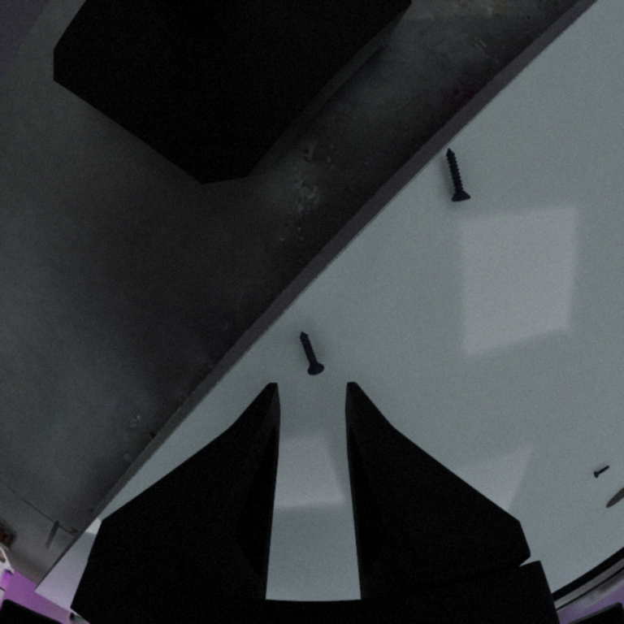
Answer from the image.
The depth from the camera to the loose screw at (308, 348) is 13 centimetres.
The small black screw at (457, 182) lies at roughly 10 centimetres from the camera.
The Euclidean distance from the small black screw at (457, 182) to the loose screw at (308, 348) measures 8 centimetres.
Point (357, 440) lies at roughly 8 centimetres from the camera.
